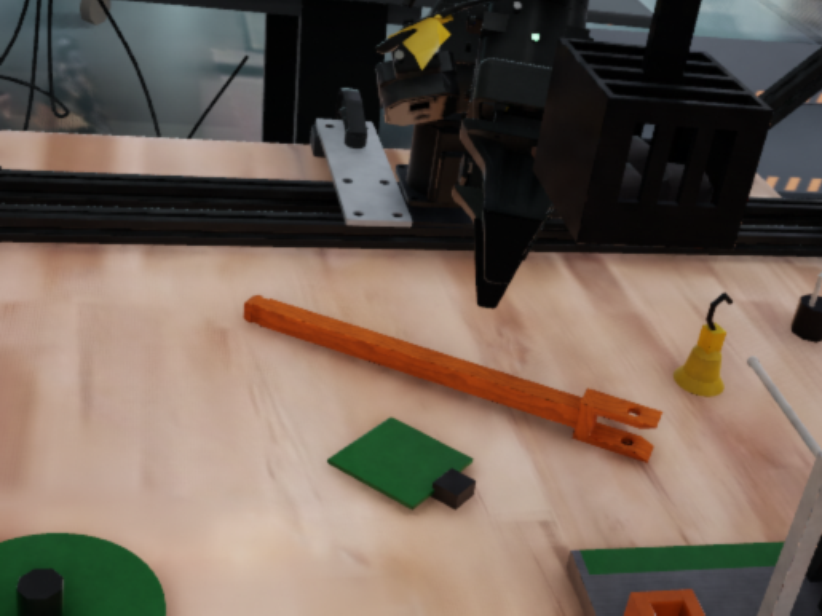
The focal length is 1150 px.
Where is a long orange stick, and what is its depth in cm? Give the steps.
Pixel: (332, 337)
Edges: (244, 307), (596, 418)
Span in pixels = sqrt((596 - 244)^2 + (418 - 307)^2) = 369 px
True span: about 24.0 cm
Depth = focal length * true span / span in pixels = 1150 * 24.0 / 369 = 74.8 cm
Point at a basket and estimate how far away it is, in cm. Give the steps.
Pixel: (583, 101)
Edges: (547, 93), (762, 145)
Span in pixels = sqrt((762 - 547)^2 + (145 - 93)^2) = 221 px
True span: about 7.9 cm
Depth = focal length * true span / span in pixels = 1150 * 7.9 / 221 = 41.1 cm
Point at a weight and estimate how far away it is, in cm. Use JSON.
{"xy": [813, 305], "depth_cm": 85.5}
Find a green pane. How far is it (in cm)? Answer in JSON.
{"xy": [396, 446], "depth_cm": 66.1}
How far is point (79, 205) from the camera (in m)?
0.846
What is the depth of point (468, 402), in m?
0.718
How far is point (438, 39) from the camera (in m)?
0.540
